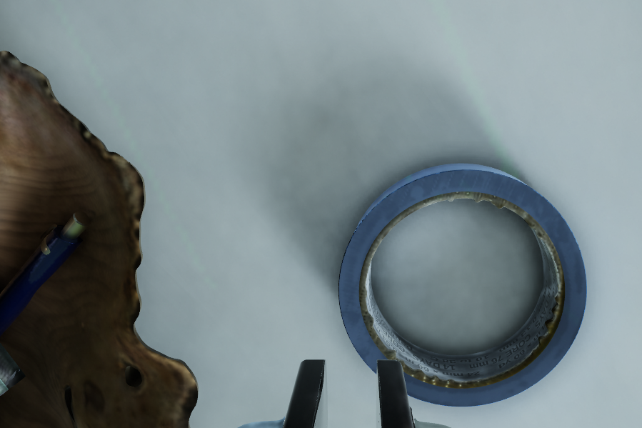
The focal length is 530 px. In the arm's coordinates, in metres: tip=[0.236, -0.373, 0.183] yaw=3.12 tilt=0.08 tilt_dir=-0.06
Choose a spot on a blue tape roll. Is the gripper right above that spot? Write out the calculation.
Blue tape roll: pixel (555, 236)
Where the gripper would land: (374, 290)
Offset right in the picture ≈ 0.069 m
Offset up in the picture ≈ 0.031 m
Picture right, in the arm's axes = (cos(yaw), sin(yaw)) = (cos(3.12), sin(3.12)) = (-1.000, 0.022)
Picture up, in the arm's axes = (-sin(yaw), cos(yaw)) = (-0.022, -1.000)
Move = offset right × picture right + offset up × picture up = 0.069 × (-1.000, 0.022) + 0.031 × (-0.022, -1.000) = (-0.070, -0.029) m
Goal = tip + move = (0.236, -0.373) + (-0.070, -0.029) = (0.166, -0.402) m
Distance to move = √((-0.070)² + (-0.029)²) = 0.076 m
Lined up (within 0.02 m)? 0.076 ≥ 0.02, so no
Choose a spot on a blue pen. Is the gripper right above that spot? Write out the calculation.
Blue pen: pixel (17, 287)
Where the gripper would land: (374, 290)
Offset right in the picture ≈ -0.140 m
Offset up in the picture ≈ 0.007 m
Picture right, in the arm's axes = (cos(yaw), sin(yaw)) = (cos(3.12), sin(3.12)) = (-1.000, 0.022)
Picture up, in the arm's axes = (-sin(yaw), cos(yaw)) = (-0.022, -1.000)
Move = offset right × picture right + offset up × picture up = -0.140 × (-1.000, 0.022) + 0.007 × (-0.022, -1.000) = (0.140, -0.010) m
Goal = tip + move = (0.236, -0.373) + (0.140, -0.010) = (0.376, -0.383) m
Distance to move = √(0.140² + (-0.010)²) = 0.140 m
Lined up (within 0.02 m)? 0.140 ≥ 0.02, so no
